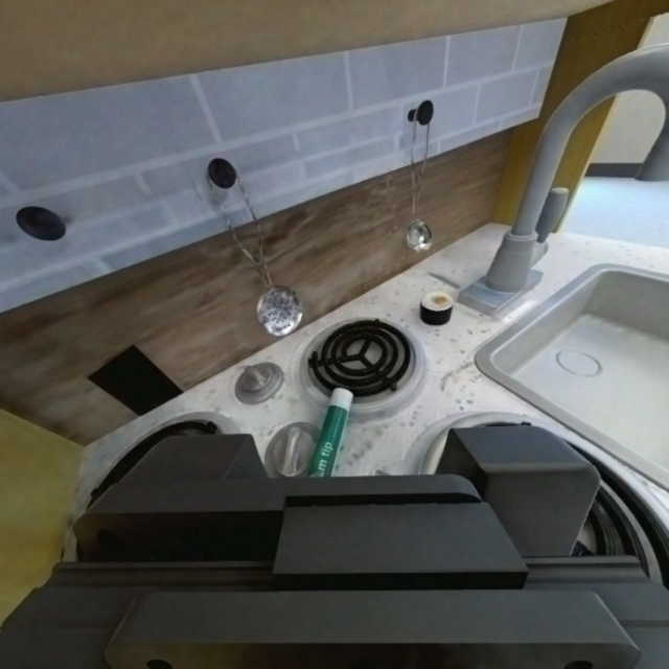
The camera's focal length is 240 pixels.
What's the distance to point (134, 459) from the camera position? Measure in cm. Roughly is fine. Leave out the unit.
Answer:
20
What distance separates the tap spout @ (631, 70) from the camera? Measure in cm. Roughly is fine. Leave out the unit.
Answer:
15
What is the distance between the camera and the stove knob @ (299, 450)? Measure in cm. Roughly is fine. Leave out the unit.
Answer:
19
